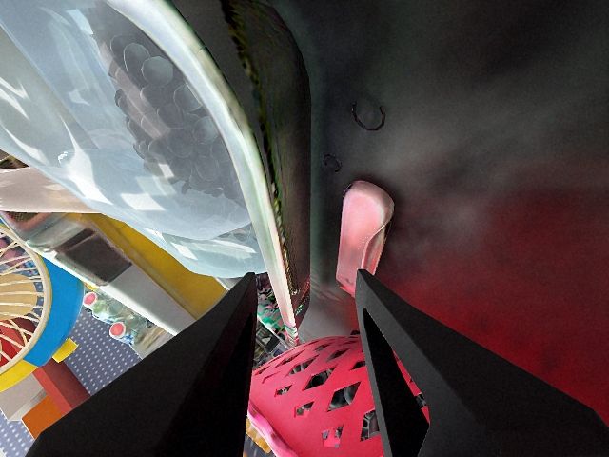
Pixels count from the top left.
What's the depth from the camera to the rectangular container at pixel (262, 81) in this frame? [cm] 8.6 centimetres
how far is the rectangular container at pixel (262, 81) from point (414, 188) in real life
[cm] 6.7 centimetres
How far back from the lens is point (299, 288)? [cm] 21.8 centimetres
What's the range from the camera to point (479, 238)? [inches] 4.4 inches
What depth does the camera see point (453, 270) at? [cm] 13.3 centimetres
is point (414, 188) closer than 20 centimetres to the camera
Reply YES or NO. YES
